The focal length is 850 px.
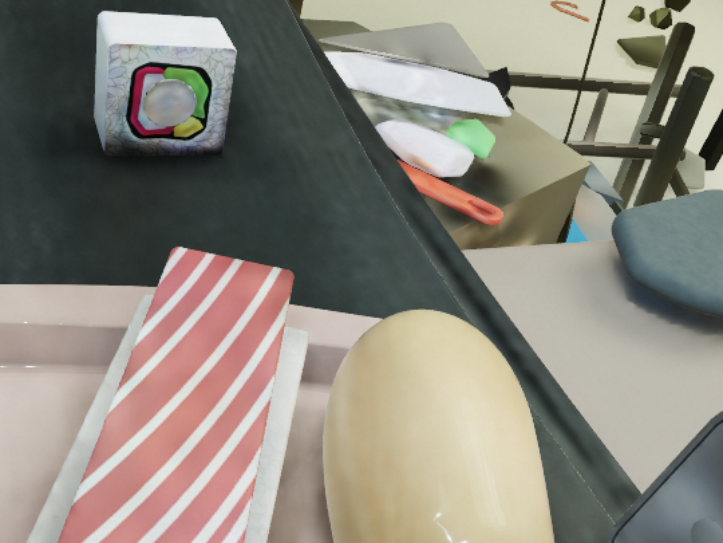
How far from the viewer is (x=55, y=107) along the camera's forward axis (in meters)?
0.28

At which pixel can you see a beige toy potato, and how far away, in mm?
(409, 481), 137 mm

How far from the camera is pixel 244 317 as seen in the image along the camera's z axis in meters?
0.16

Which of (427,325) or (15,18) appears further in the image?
(15,18)

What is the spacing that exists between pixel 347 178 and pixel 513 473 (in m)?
0.16

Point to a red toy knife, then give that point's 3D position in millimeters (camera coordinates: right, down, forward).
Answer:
(459, 203), at (87, -60, 749)

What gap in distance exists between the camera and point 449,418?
144mm

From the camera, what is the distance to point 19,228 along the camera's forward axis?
0.736 ft

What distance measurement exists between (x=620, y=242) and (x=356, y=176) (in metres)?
0.41

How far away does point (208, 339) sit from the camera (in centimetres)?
15.5

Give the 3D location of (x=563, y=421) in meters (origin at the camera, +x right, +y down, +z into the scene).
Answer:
(0.051, 0.038, 0.215)

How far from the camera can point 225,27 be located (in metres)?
0.35

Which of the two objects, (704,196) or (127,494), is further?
(704,196)

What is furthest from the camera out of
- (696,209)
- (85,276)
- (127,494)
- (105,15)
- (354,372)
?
(696,209)

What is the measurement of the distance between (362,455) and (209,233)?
0.371 ft

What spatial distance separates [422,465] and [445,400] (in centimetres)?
1.3

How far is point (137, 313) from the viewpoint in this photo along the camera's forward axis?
17.3 cm

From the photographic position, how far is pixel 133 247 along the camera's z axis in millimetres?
229

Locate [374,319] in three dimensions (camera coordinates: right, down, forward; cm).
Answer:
(0.3, 1.2, 20.8)
